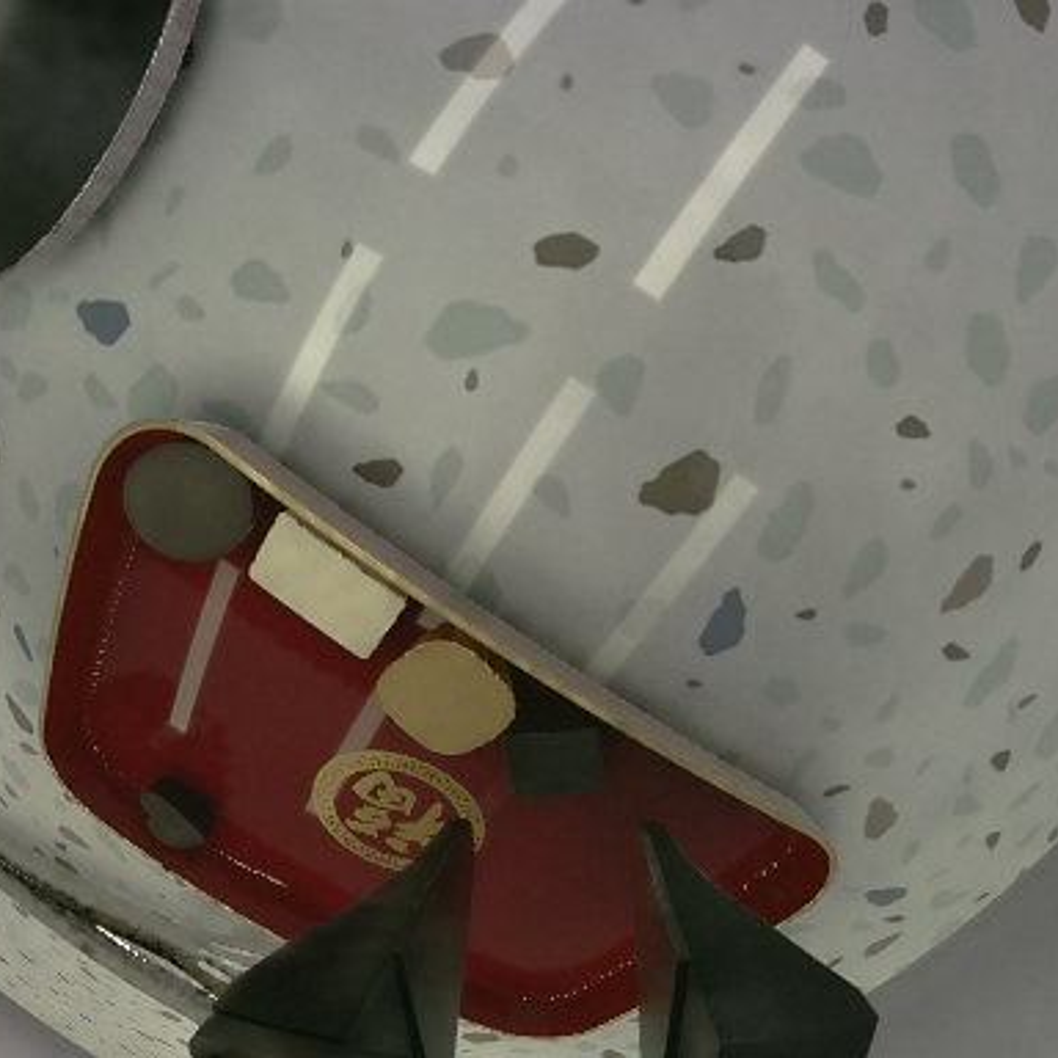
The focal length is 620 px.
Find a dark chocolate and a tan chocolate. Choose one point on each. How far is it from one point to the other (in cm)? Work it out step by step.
Dark chocolate: at (535, 745), depth ≈ 14.4 cm
Tan chocolate: at (461, 703), depth ≈ 13.3 cm
Difference in the image plane ≈ 2.1 cm
Depth difference = 14.4 - 13.3 = 1.1 cm
Total distance = √(difference in the image plane² + depth difference²) = √(2.1² + 1.1²) = 2.4 cm
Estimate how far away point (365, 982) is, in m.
0.070
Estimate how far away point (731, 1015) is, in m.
0.064
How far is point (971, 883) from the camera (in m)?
0.198
